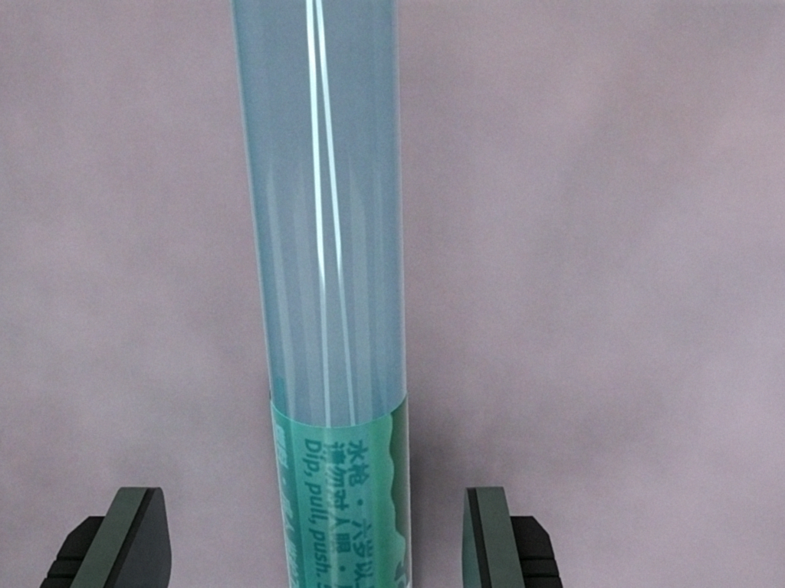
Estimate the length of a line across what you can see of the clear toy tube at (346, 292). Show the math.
Physical size ~ 2.6 cm
Edge pixels: (260, 295), (403, 291)
Apparent size = sqrt((403 - 260)**2 + (295 - 291)**2) = 143 px
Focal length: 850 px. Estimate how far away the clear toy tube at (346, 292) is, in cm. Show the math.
Distance from the camera = focal length * physical size / apparent size = 850 * 2.6 / 143 = 15.5 cm
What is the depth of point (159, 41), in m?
0.17
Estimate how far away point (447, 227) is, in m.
0.17
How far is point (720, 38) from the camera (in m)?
0.15
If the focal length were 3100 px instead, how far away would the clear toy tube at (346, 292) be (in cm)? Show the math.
Distance from the camera = focal length * physical size / apparent size = 3100 * 2.6 / 143 = 56.4 cm
